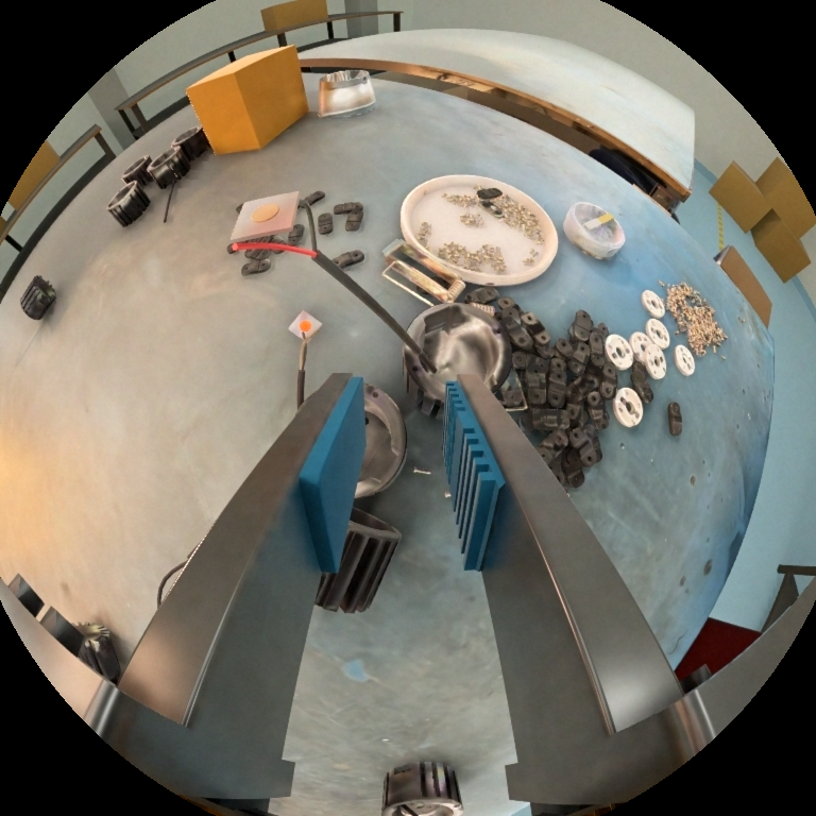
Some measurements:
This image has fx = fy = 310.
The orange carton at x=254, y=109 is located 379 millimeters from the end effector's fingertips.
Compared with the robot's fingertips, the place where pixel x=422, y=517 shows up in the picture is lower.
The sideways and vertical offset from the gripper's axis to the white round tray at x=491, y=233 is 63 millimeters to the right and 77 millimeters up.
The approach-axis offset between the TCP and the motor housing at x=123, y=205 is 193 millimeters.
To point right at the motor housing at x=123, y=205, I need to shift 329 millimeters to the left and 176 millimeters up.
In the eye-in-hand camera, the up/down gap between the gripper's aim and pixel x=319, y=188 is 127 millimeters up.
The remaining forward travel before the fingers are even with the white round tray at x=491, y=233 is 155 millimeters.
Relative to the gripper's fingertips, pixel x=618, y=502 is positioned 130 millimeters to the right, 78 millimeters down and 41 millimeters forward.
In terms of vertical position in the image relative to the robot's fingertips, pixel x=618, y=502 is further down.
